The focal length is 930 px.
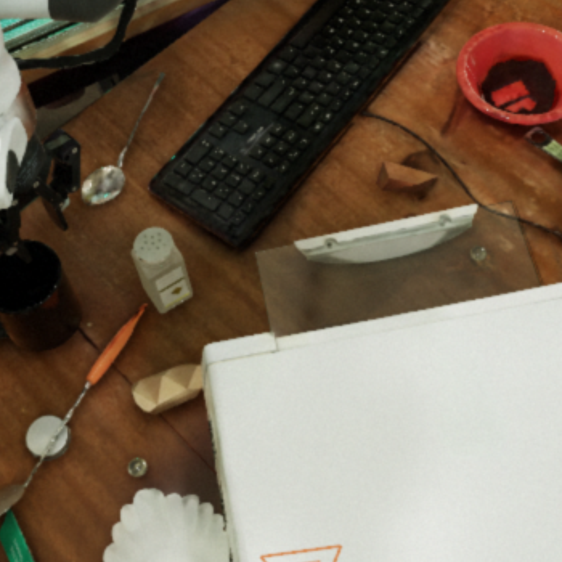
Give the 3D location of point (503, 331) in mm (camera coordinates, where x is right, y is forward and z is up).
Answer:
(173, 740, -39)

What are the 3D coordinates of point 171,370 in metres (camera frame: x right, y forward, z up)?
(-0.110, 0.933, -0.089)

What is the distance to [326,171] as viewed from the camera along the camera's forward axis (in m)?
1.065

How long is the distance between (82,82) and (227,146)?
1.076ft

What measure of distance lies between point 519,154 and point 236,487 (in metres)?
0.559

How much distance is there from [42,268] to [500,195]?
1.649 ft

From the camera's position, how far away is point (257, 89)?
1.101 meters

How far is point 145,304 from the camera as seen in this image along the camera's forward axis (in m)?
0.983

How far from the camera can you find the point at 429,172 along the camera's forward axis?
1.057m

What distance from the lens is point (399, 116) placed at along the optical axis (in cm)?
109.6

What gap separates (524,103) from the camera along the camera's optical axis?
3.586 ft

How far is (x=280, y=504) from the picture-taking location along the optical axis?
687 mm

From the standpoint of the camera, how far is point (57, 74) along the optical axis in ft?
4.088

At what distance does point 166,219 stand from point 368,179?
0.232m
